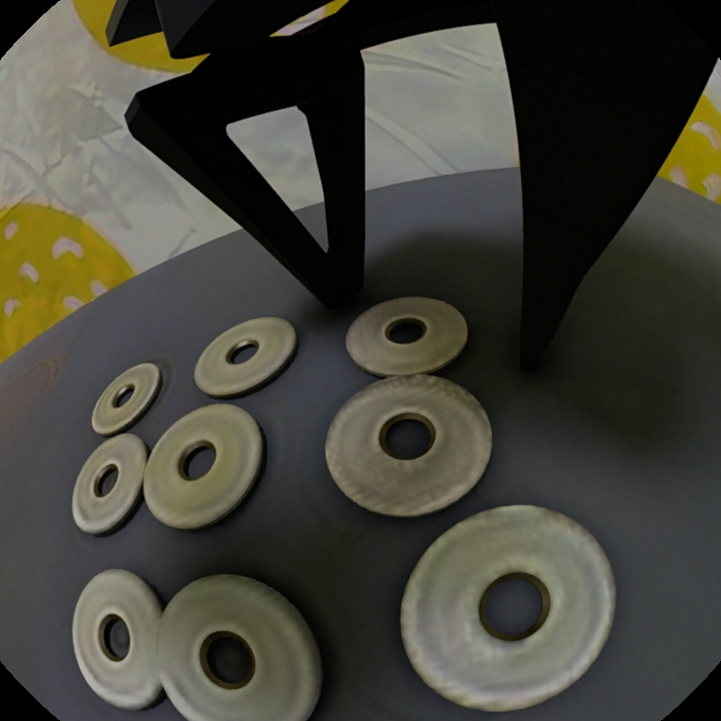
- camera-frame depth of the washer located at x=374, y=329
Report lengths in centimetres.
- Approx. 8.2 cm.
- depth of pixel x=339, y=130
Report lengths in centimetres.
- Approx. 7.4 cm.
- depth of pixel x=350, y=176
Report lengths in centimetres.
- Approx. 8.1 cm.
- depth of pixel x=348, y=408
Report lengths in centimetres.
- Approx. 6.5 cm.
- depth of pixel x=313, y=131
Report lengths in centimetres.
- Approx. 8.0 cm.
